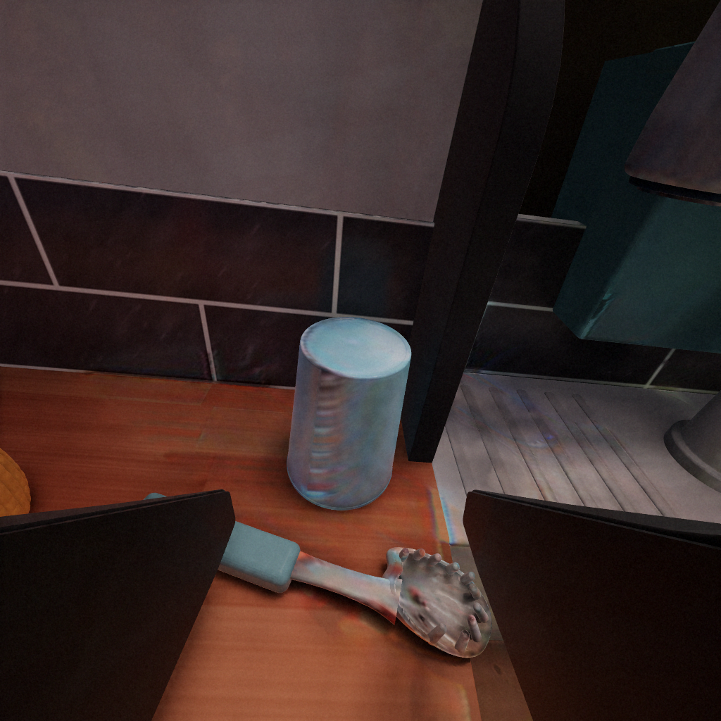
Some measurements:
how far point (x=427, y=429) from gripper fingers
(A) 4 centimeters
(B) 7 centimeters
(C) 2 centimeters
(D) 12 centimeters
B

Need the vertical delta between the gripper's pointing axis and point (x=322, y=370) in tool coordinates.
(A) down by 3 centimeters
(B) up by 3 centimeters
B

To grab point (x=444, y=273), do I steer left or right?
(A) left
(B) right
B

In the approach direction, what's the distance between the fingertips and point (x=322, y=370)?
(A) 1 centimeter
(B) 3 centimeters
B

Forward gap along the approach axis between gripper tips and point (x=444, y=273)?
(A) 6 centimeters
(B) 24 centimeters
(C) 12 centimeters
(D) 3 centimeters
A

To aim the TCP right at point (x=444, y=273), is that up or down in the image?
(A) up
(B) down
A

